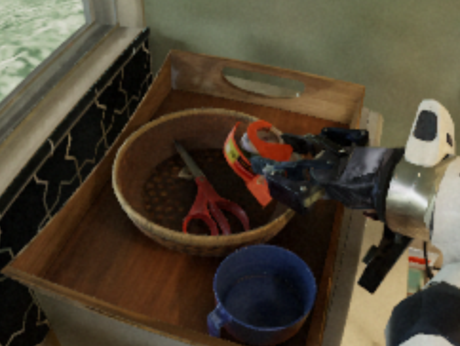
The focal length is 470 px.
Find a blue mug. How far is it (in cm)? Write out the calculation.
Pixel: (282, 299)
Endpoints: (215, 286), (313, 304)
Span in the image = sqrt((313 - 215)^2 + (304 - 286)^2) = 100 px
Real span ≈ 10.8 cm
Distance from the camera = focal length * real span / span in the image = 470 * 10.8 / 100 = 50.8 cm
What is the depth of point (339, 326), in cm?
50.1
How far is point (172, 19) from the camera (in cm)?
93.8
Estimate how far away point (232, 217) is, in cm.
60.3
